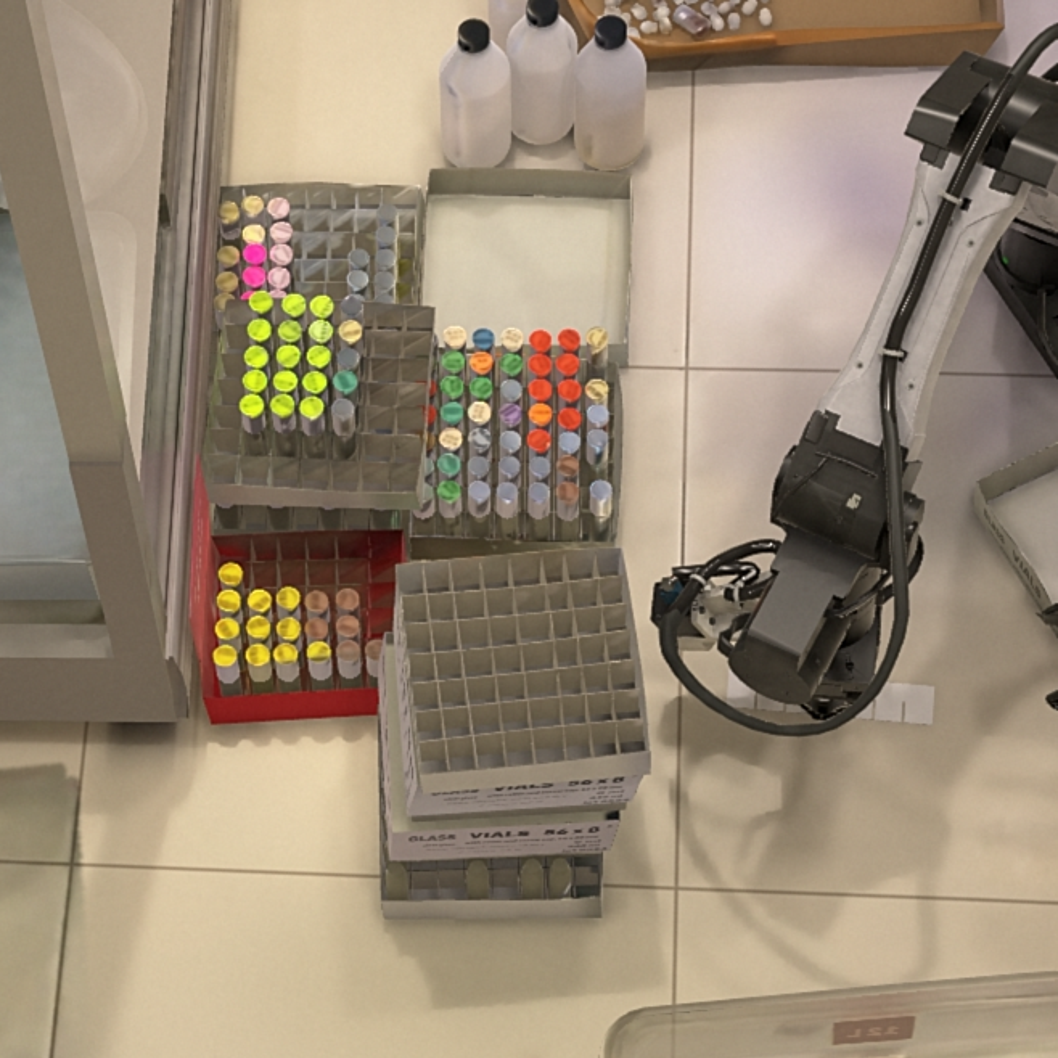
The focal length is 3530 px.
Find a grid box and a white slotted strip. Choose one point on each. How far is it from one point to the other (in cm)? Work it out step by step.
Grid box: at (528, 669), depth: about 222.5 cm
White slotted strip: at (889, 709), depth: about 238.7 cm
Gap across the image: about 26.0 cm
Depth gap = 238.7 - 222.5 = 16.2 cm
Distance = sqrt(gap across the image^2 + depth gap^2) = sqrt(26.0^2 + 16.2^2) = 30.6 cm
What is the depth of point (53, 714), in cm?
236.6
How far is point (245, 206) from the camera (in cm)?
252.7
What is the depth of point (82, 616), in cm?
231.2
